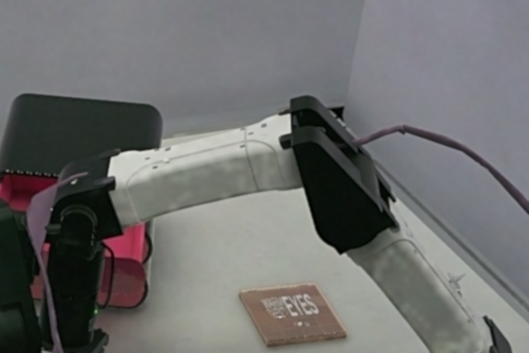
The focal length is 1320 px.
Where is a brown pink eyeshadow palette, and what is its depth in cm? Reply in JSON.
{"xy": [309, 320], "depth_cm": 161.2}
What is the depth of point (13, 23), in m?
1.803
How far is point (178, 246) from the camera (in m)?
1.744
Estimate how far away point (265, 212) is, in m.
1.824
